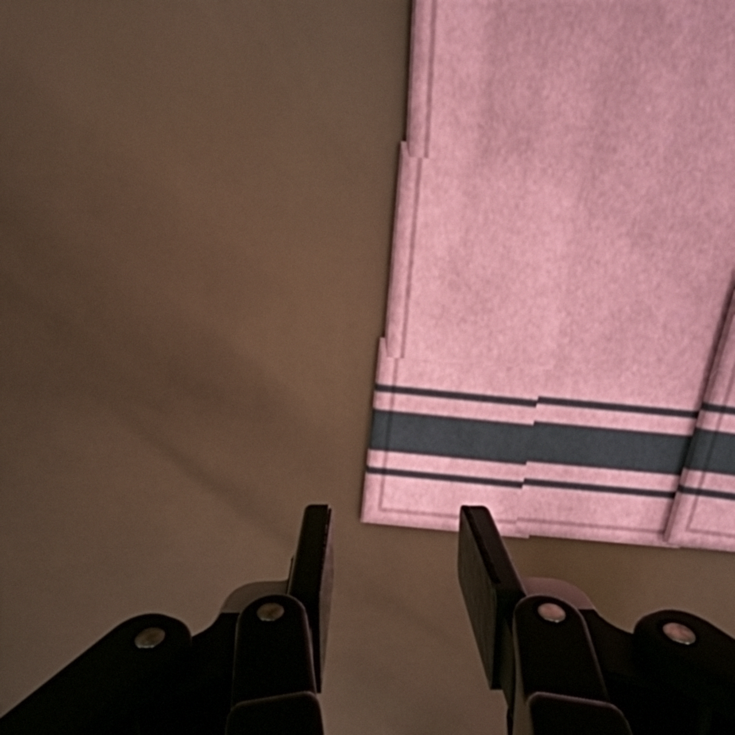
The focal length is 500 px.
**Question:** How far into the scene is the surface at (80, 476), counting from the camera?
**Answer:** The depth is 230 mm.

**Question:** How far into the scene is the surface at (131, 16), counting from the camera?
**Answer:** The depth is 191 mm.

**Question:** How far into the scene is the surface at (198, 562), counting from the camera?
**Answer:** The depth is 239 mm.

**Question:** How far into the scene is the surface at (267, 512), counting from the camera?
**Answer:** The depth is 233 mm.

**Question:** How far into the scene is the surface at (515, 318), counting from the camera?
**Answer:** The depth is 209 mm.

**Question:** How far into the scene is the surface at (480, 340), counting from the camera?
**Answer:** The depth is 211 mm.

